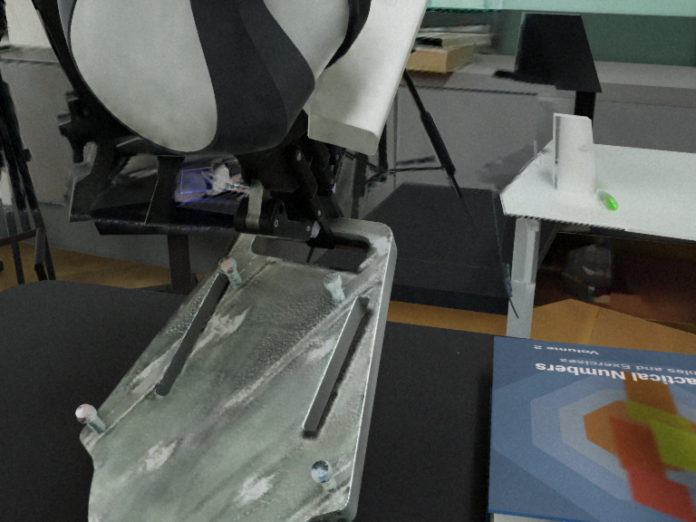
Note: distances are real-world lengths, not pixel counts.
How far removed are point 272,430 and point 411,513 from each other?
11.9cm

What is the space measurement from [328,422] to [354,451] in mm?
26

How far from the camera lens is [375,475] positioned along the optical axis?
59.5cm

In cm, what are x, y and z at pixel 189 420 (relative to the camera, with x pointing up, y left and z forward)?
(-10.0, 10.0, 52.8)

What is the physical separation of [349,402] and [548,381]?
19.6cm

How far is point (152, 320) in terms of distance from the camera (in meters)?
0.839

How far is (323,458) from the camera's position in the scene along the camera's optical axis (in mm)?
491

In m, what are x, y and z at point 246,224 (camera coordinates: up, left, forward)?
(0.023, 0.063, 0.517)

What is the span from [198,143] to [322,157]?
0.250 metres

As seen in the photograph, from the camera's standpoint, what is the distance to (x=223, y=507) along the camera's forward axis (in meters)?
0.486

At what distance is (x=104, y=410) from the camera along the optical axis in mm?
548

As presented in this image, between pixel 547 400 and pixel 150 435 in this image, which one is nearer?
pixel 150 435

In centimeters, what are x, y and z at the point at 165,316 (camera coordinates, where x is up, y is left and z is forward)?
(-5.6, 18.5, 84.8)

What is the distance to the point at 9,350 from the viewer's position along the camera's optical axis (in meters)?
0.779

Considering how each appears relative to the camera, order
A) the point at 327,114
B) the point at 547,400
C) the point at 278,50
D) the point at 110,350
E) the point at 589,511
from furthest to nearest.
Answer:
the point at 110,350, the point at 547,400, the point at 589,511, the point at 327,114, the point at 278,50

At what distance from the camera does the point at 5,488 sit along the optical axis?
58.3cm

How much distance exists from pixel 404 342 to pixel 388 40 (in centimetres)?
40.1

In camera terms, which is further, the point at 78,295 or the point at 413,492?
the point at 78,295

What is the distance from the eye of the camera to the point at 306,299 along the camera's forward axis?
0.567 meters

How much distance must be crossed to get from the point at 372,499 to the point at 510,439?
10.3 cm

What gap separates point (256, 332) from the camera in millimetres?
560

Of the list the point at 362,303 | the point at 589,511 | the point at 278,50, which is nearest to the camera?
the point at 278,50
